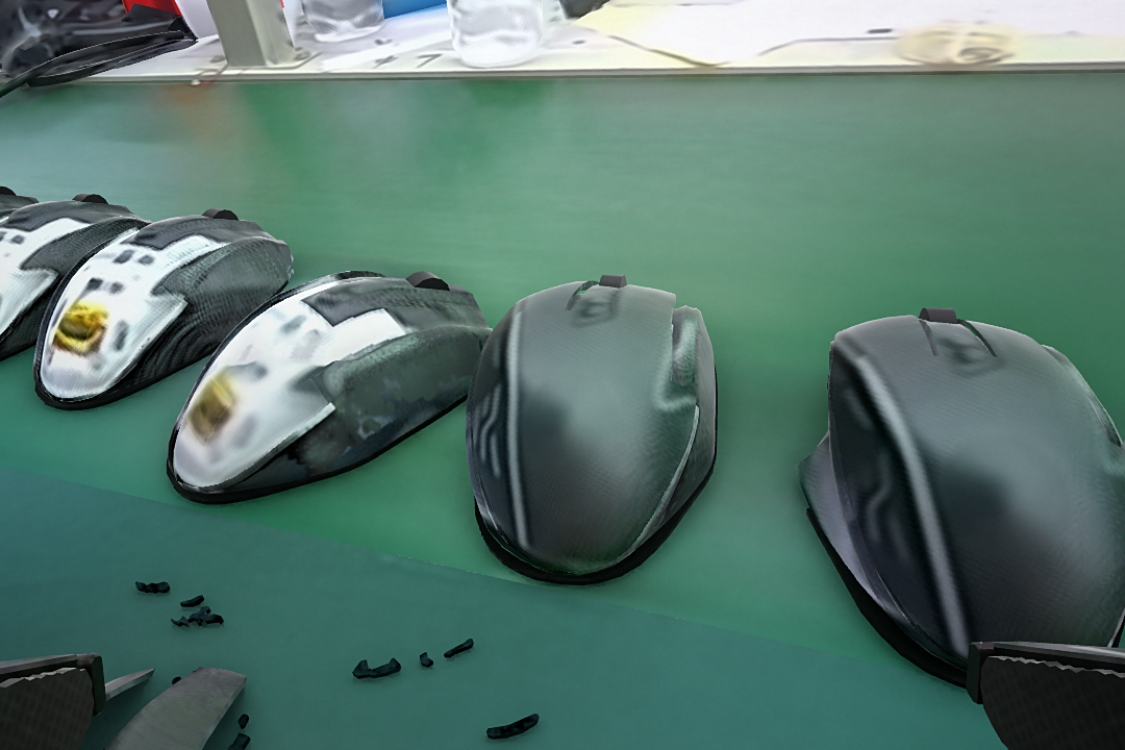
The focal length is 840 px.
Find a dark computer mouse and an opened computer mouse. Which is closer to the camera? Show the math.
Dark computer mouse: at (954, 426), depth ~ 19.4 cm
Opened computer mouse: at (326, 351), depth ~ 26.3 cm
Compare the depths: 19.4 < 26.3
Closer to the camera: dark computer mouse
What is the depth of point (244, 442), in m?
0.26
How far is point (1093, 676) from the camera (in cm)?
6.3
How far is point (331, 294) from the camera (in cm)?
27.8
